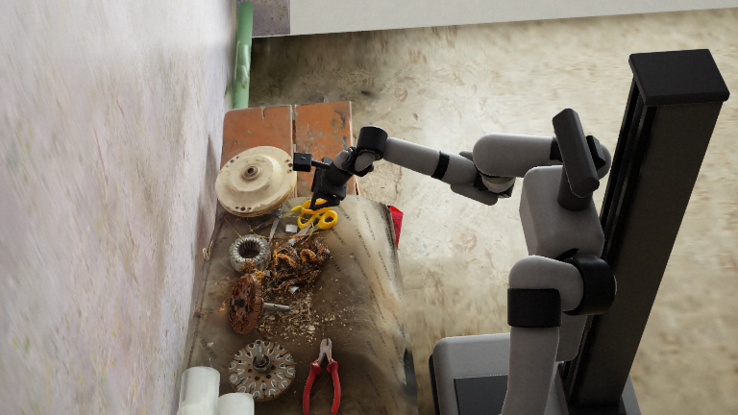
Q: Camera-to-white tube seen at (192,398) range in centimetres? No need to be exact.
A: 183 cm.
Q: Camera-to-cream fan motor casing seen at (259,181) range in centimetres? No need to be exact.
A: 222 cm.
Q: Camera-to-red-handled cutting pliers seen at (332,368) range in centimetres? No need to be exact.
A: 193 cm.
